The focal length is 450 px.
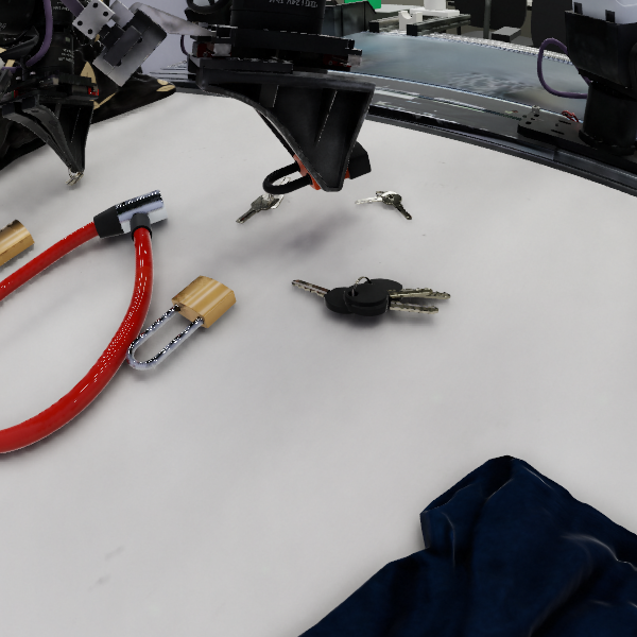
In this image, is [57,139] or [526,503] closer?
[526,503]

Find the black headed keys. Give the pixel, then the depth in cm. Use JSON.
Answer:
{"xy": [376, 291], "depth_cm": 25.1}

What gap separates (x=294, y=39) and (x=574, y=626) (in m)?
0.292

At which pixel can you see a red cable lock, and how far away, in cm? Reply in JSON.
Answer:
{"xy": [123, 218], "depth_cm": 33.0}

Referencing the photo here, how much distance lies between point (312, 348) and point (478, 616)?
0.157 m

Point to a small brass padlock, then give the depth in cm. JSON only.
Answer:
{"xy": [191, 299], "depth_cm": 25.6}

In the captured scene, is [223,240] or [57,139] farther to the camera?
[57,139]

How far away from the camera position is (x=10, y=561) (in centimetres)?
15.6

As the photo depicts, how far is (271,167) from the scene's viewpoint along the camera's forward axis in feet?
1.335

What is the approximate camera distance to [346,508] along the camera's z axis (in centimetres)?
17.5

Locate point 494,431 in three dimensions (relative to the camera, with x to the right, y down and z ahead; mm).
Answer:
(81, 53, 192)

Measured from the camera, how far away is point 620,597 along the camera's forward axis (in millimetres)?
113

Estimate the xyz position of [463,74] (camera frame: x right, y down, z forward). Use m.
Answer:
(0.230, -0.380, 0.603)

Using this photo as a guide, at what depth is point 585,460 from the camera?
173 mm

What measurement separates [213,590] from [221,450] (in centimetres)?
6.7

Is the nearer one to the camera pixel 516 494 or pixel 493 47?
pixel 516 494

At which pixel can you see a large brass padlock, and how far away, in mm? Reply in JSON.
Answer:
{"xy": [10, 234], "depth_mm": 343}

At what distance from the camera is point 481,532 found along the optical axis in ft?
0.485

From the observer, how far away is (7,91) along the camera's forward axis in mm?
323

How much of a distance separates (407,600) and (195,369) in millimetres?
158

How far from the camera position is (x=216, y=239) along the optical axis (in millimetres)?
326
